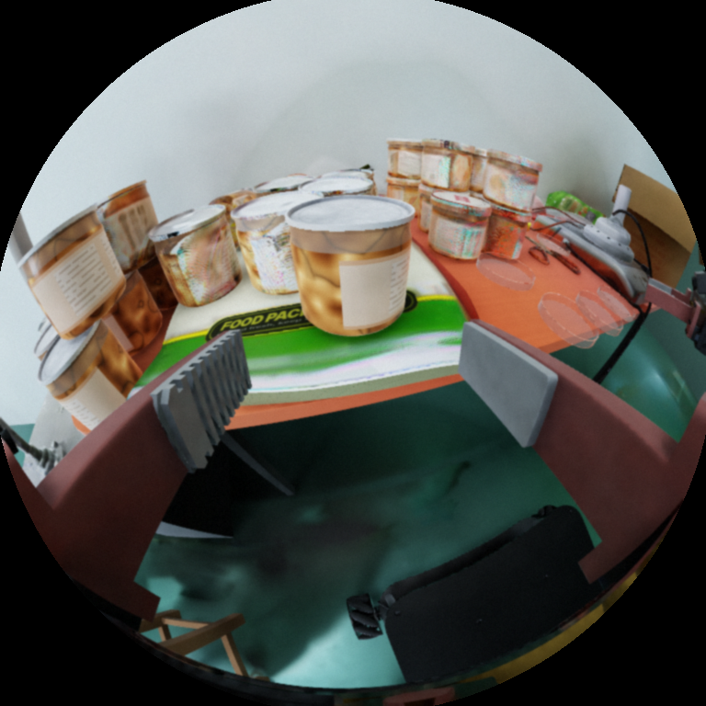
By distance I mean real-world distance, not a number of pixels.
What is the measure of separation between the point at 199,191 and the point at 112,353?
54.0 centimetres

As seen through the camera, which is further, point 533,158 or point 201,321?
point 533,158

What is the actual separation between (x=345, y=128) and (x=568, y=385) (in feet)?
2.17

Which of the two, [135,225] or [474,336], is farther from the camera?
[135,225]

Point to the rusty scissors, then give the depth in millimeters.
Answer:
[554, 254], 356 millimeters

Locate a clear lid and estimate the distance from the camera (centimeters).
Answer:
(494,267), 30.0 centimeters

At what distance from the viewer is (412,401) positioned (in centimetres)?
100.0

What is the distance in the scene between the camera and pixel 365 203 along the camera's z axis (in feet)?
0.52

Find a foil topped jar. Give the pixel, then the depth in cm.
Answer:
(200,264), 18.5 cm

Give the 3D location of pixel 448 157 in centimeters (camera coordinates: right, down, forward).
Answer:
(13.9, -28.5, 26.7)

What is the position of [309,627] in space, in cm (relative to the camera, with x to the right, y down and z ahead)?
(-13.3, 83.8, 41.8)

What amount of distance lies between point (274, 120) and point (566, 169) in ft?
3.34

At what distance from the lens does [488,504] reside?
0.68 metres

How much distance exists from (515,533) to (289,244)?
87.2 cm

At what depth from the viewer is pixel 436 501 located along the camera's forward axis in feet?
2.34

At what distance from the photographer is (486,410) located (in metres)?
0.94

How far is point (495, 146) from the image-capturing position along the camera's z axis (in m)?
0.47

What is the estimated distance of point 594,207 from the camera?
0.63 m

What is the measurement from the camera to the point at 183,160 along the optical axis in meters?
0.37

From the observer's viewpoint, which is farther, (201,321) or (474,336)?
(201,321)
